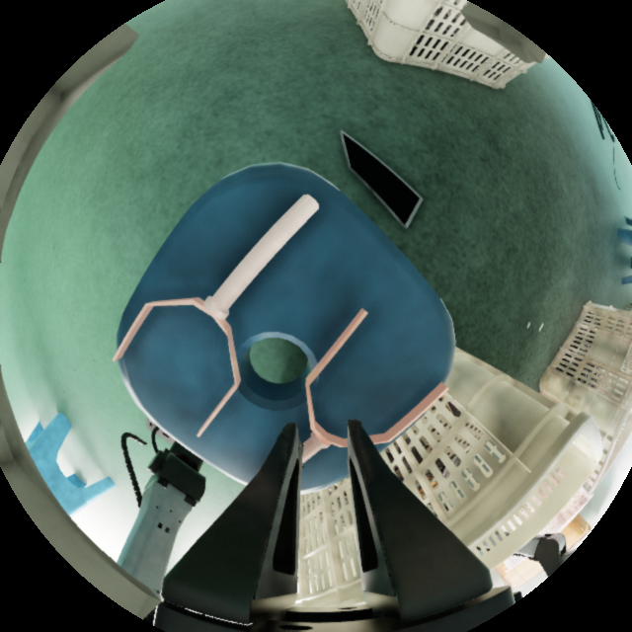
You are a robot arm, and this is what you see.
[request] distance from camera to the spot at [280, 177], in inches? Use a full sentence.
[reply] The scene depth at the spot at [280, 177] is 3.7 inches.
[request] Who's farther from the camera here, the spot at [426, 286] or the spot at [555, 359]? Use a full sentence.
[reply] In terms of distance to the camera, between the spot at [426, 286] and the spot at [555, 359] the larger belongs to the spot at [555, 359].
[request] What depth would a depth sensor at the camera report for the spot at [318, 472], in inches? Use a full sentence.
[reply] The spot at [318, 472] has a depth from the camera of 5.1 inches.
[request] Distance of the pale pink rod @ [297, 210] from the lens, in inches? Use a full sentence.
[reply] The pale pink rod @ [297, 210] appears at a camera distance of 3.5 inches.
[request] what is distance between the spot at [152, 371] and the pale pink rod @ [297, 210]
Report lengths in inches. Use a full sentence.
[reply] From the spot at [152, 371] to the pale pink rod @ [297, 210] it is 4.4 inches.
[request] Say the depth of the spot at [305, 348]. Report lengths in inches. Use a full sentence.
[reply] The camera is separated from the spot at [305, 348] by 4.5 inches.
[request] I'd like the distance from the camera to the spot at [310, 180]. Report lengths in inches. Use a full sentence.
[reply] From where the picture was taken, the spot at [310, 180] is about 3.8 inches away.
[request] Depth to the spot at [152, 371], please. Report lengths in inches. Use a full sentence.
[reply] The distance from the camera to the spot at [152, 371] comes out to 4.3 inches.
